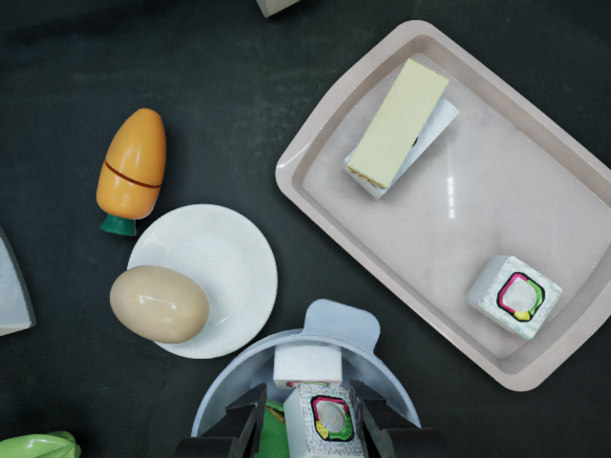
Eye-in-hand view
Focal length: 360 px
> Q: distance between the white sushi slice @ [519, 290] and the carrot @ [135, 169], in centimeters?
24.1 cm
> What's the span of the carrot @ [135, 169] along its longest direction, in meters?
0.080 m
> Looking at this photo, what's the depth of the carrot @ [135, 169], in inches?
8.4 in
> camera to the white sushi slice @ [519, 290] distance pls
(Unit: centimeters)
21.3 cm
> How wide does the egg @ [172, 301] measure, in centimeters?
5.7 cm
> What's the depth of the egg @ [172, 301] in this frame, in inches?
7.8 in
